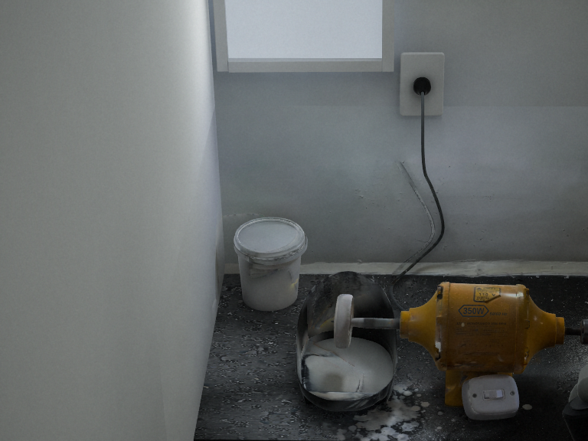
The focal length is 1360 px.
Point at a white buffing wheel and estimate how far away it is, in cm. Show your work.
Position in the image: (340, 340)
Endpoints: (341, 348), (345, 294)
Size in the image = √((345 − 341)² + (348 − 294)²) = 54 px
Actual size ≈ 8.6 cm
Depth = focal length × actual size ÷ size in the image = 1360 × 8.6 ÷ 54 = 216.6 cm
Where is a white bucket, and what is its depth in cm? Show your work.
Position in the image: (282, 276)
Endpoints: (240, 279), (300, 270)
Size in the image = √((300 − 240)² + (279 − 270)²) = 61 px
Actual size ≈ 10.6 cm
Depth = focal length × actual size ÷ size in the image = 1360 × 10.6 ÷ 61 = 236.3 cm
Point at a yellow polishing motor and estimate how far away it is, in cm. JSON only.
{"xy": [459, 328], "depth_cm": 208.2}
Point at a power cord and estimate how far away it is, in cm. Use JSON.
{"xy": [420, 89], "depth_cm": 228.4}
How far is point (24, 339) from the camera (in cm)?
109.9
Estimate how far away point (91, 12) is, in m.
1.351
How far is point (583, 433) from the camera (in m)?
1.587
